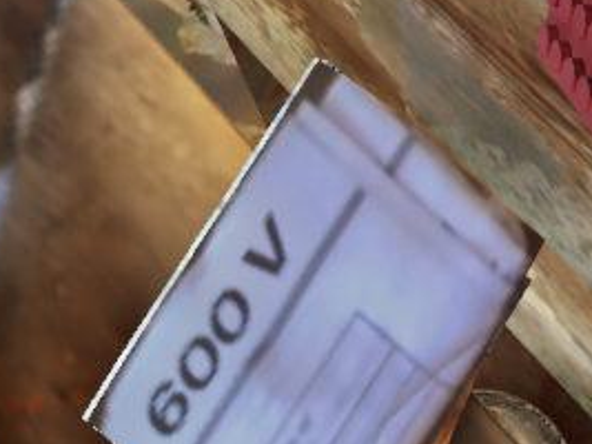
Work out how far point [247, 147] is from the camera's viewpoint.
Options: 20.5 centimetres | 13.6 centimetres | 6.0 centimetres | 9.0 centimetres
13.6 centimetres
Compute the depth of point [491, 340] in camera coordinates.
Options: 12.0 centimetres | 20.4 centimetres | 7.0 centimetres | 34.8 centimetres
12.0 centimetres
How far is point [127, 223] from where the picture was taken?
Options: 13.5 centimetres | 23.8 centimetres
13.5 centimetres
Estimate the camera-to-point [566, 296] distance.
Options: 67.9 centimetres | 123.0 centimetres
67.9 centimetres
